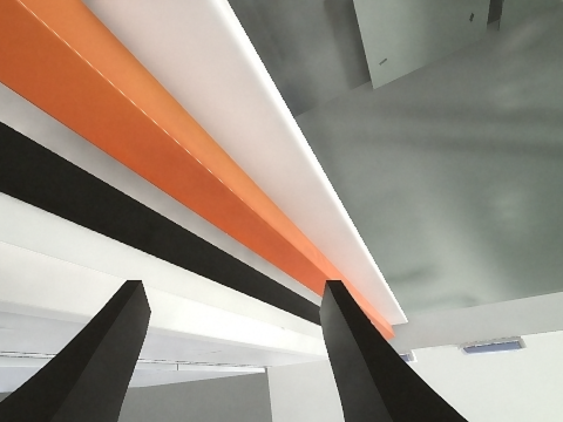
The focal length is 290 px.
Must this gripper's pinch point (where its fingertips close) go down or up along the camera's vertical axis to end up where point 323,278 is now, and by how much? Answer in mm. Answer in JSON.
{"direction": "down", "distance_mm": 20}

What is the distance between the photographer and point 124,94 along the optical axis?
8.0 cm

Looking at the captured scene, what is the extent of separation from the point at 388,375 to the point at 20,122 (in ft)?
0.518

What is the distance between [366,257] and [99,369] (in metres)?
0.244

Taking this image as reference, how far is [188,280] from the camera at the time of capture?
27.1cm

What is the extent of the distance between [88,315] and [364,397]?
186 millimetres

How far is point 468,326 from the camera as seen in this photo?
2.066 feet

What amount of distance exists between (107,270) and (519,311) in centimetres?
71.7

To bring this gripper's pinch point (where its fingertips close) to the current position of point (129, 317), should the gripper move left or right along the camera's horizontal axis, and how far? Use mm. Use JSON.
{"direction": "left", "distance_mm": 35}

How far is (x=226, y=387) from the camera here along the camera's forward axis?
1.593 metres

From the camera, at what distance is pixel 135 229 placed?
0.242m

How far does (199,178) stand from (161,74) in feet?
0.132

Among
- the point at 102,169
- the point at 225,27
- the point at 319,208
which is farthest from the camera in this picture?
the point at 319,208

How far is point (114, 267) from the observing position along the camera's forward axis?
20.0cm

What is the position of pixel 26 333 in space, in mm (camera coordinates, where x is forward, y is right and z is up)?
(233, -226, -109)

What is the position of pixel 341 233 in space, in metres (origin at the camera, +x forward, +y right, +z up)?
(0.235, 0.046, -0.018)

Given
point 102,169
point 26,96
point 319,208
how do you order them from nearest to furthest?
point 26,96
point 102,169
point 319,208

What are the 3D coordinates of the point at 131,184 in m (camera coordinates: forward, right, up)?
(0.148, -0.081, 0.014)

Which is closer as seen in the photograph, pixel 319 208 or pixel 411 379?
pixel 411 379

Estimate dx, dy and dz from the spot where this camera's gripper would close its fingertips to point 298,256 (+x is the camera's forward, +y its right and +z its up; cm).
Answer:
(8.0, 3.0, 0.5)

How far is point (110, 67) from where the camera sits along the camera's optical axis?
0.259ft

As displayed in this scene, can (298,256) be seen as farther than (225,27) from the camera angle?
Yes

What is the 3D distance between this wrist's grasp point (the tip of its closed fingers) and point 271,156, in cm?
7.0

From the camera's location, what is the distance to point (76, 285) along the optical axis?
176 millimetres

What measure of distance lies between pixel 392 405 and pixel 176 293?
0.713 ft

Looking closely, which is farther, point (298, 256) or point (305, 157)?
point (298, 256)

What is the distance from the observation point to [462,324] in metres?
0.632
